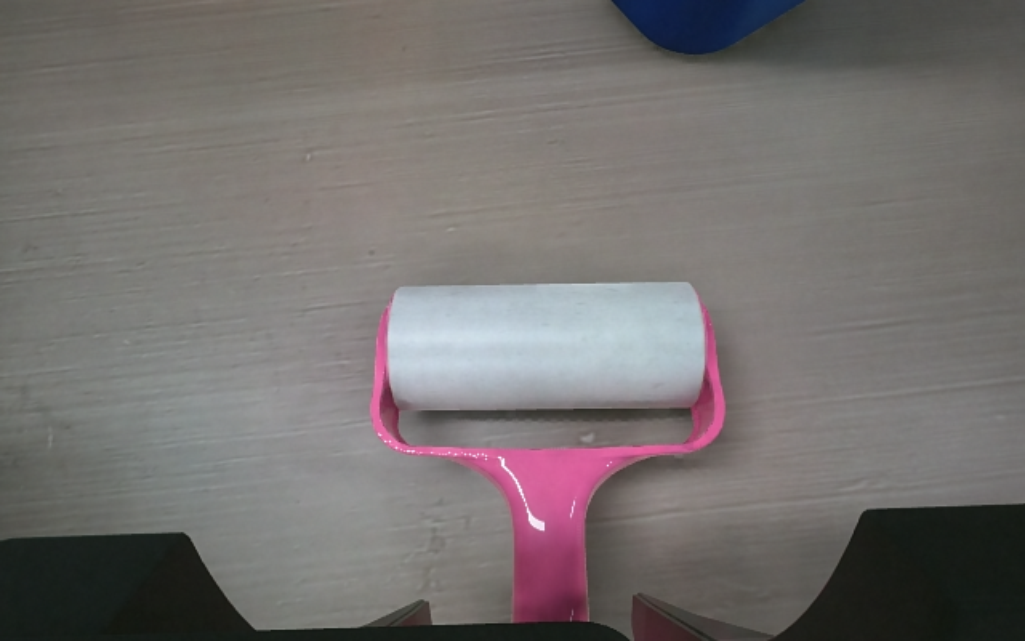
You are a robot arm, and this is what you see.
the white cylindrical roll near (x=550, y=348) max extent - 3.9 inches
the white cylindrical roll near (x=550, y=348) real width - 1.6 inches
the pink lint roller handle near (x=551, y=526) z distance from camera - 6.2 inches
